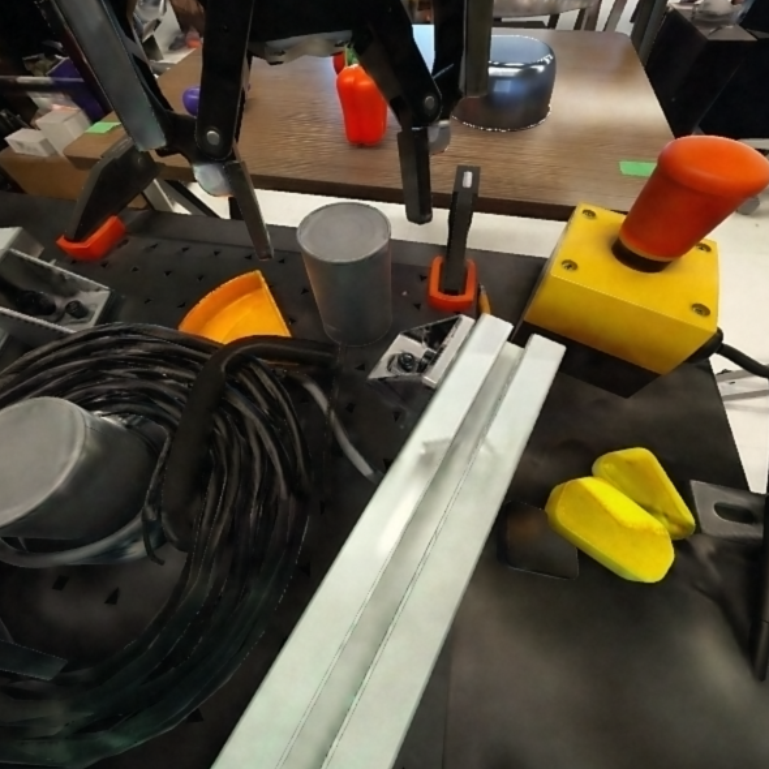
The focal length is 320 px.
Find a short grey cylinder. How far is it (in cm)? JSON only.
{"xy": [90, 488], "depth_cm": 10.6}
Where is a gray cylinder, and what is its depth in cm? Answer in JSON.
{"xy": [349, 239], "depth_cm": 14.5}
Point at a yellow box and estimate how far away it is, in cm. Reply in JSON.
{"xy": [618, 316], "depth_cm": 15.1}
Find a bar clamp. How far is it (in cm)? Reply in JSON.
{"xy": [454, 295], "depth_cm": 19.6}
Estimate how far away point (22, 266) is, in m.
0.186
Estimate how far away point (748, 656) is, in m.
0.129
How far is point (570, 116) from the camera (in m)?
0.356
